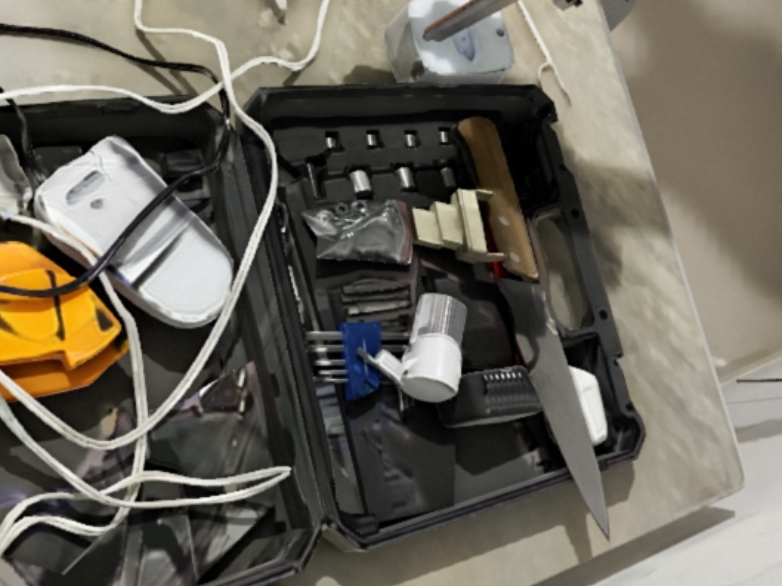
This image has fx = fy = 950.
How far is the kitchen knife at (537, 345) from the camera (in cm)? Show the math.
Physical size: about 30.8 cm
Edges: (468, 118), (588, 510)
Size in pixels = sqrt((588 - 468)^2 + (510 - 118)^2) = 410 px
Distance from the camera = focal length * physical size / size in pixels = 950 * 30.8 / 410 = 71.4 cm
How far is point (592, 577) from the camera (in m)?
0.80
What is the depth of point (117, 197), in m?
0.56
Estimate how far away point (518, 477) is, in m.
0.72
